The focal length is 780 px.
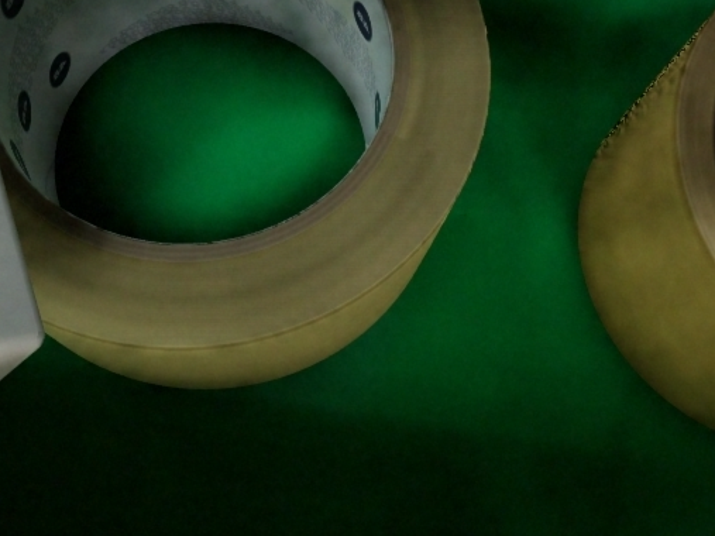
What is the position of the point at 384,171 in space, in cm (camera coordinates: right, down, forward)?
(0.5, -1.7, 14.1)

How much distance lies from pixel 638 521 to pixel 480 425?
0.04 m

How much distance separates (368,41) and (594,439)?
0.10 meters

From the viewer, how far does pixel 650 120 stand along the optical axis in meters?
0.16

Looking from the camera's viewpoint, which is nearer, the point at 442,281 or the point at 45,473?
the point at 45,473

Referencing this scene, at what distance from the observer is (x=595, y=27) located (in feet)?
0.69

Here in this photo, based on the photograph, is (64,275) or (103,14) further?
(103,14)

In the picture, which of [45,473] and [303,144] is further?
[303,144]

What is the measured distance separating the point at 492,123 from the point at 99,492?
0.13m

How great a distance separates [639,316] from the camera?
6.68 inches

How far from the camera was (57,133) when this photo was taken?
0.19 m

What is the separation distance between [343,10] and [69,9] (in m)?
0.06

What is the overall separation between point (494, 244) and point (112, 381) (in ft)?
0.31

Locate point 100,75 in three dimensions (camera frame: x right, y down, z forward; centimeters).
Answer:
(-6.5, -4.8, 19.4)

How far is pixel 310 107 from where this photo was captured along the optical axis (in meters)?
0.20

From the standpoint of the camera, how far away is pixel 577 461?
177 mm

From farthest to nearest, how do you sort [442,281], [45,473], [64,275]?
[442,281], [45,473], [64,275]

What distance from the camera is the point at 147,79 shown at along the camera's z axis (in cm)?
19.5

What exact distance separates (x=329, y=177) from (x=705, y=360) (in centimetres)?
9.2

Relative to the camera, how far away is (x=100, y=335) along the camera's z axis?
12.8 cm

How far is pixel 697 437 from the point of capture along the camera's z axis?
0.595 ft

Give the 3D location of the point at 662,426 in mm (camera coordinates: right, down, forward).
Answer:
(69, 36, 181)

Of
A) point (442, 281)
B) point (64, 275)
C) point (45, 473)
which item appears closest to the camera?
point (64, 275)
